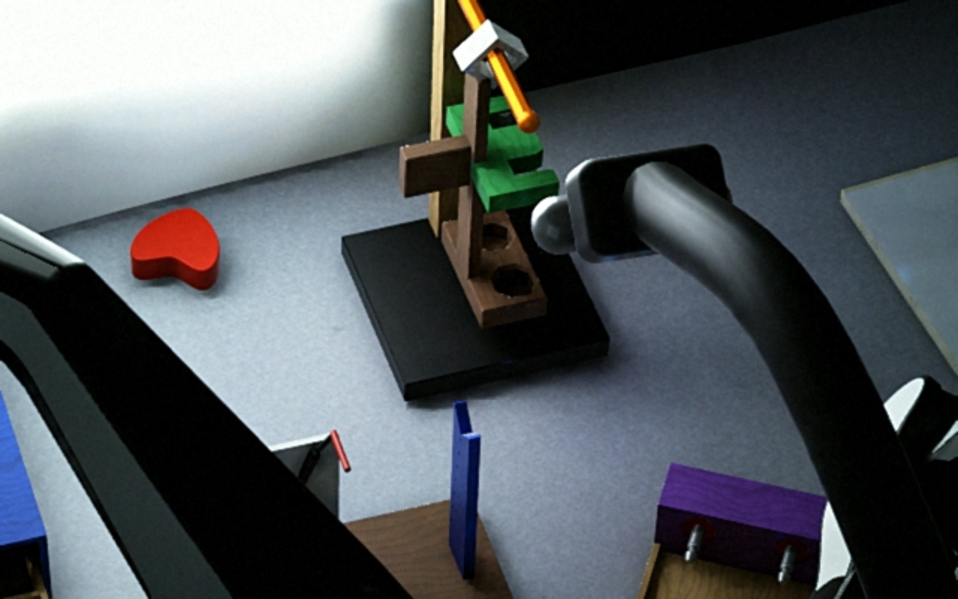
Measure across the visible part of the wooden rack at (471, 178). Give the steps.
Physical size ≈ 8.4 cm
Edges: (402, 196), (543, 161)
Apparent size = sqrt((543 - 402)^2 + (196 - 161)^2) = 145 px
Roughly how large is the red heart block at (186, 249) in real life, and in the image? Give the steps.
Physical size ≈ 5.5 cm
Edges: (130, 249), (220, 249)
Apparent size = 220 - 130 = 90 px
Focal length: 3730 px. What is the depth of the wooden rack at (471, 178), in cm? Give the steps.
Depth = focal length * physical size / apparent size = 3730 * 8.4 / 145 = 216.1 cm
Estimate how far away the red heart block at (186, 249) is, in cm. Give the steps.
Depth = focal length * physical size / apparent size = 3730 * 5.5 / 90 = 227.9 cm
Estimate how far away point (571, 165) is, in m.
2.367
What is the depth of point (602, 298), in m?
2.288
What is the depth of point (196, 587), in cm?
152.3
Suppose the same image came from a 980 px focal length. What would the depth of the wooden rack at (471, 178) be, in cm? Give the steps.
Depth = focal length * physical size / apparent size = 980 * 8.4 / 145 = 56.8 cm
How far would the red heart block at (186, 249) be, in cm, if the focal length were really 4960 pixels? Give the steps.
Depth = focal length * physical size / apparent size = 4960 * 5.5 / 90 = 303.1 cm
